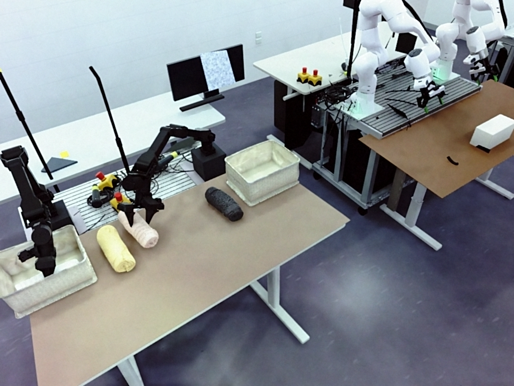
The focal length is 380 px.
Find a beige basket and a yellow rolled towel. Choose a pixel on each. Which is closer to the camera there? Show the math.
Beige basket: pixel (264, 180), depth ≈ 167.3 cm
Yellow rolled towel: pixel (105, 240), depth ≈ 149.4 cm
Compare the depths: 149.4 < 167.3
Closer to the camera: yellow rolled towel
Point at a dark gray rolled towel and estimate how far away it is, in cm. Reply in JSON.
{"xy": [225, 203], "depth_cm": 163.9}
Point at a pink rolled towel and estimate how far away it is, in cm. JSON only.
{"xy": [149, 235], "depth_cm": 148.8}
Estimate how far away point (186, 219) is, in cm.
167.2
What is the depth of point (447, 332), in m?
2.192
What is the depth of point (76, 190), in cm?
206.5
